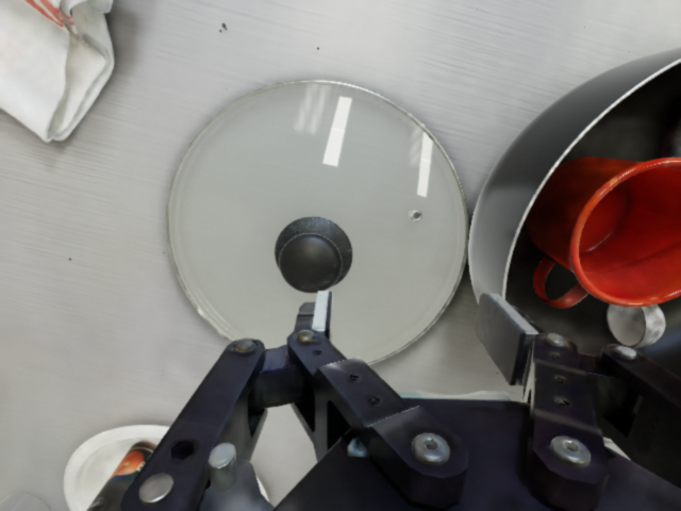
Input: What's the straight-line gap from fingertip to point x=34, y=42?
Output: 300 millimeters
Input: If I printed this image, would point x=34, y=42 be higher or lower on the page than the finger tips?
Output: Higher
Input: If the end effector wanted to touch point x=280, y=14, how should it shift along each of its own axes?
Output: Left: 72 millimeters, up: 153 millimeters, forward: 144 millimeters
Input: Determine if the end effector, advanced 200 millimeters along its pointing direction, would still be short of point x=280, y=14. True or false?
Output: False
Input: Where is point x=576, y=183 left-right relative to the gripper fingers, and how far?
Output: Right: 123 millimeters
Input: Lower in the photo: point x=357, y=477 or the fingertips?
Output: Point x=357, y=477
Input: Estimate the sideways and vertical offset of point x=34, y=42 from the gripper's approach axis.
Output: Left: 237 millimeters, up: 132 millimeters
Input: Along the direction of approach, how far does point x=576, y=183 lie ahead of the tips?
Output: 87 millimeters
